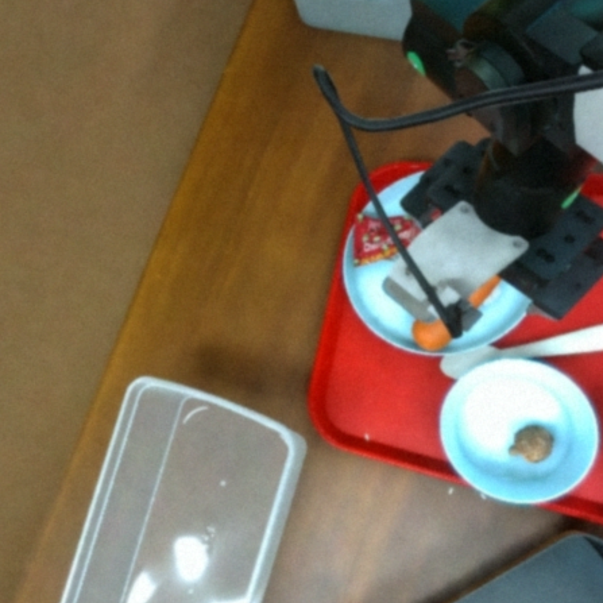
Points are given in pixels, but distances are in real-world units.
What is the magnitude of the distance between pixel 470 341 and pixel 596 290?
0.117 metres

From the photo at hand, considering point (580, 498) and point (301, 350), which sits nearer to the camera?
point (580, 498)

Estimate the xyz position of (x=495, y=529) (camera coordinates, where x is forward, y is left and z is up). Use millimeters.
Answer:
(505, -177, -211)

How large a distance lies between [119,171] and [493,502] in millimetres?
501

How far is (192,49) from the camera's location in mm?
615

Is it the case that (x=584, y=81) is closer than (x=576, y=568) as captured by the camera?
Yes

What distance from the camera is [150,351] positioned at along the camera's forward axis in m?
0.639

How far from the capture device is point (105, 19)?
1.611ft

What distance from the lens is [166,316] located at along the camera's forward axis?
2.106 ft

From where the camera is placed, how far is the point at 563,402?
496 millimetres

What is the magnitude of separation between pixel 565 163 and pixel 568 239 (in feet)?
0.265

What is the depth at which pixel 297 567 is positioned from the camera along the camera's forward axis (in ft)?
1.789

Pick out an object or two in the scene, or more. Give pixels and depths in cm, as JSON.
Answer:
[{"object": "clear plastic bin", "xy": [170, 522], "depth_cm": 58.5}, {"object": "light blue bowl", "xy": [480, 435], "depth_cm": 51.6}, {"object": "brown food scrap", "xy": [526, 444], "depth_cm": 47.8}]

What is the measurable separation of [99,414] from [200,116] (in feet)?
1.291

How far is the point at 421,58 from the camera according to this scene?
331mm

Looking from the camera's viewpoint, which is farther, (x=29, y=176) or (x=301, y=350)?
(x=301, y=350)

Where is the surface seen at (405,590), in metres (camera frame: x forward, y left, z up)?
(0.515, -0.099, -0.278)

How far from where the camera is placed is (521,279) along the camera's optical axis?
1.210 ft
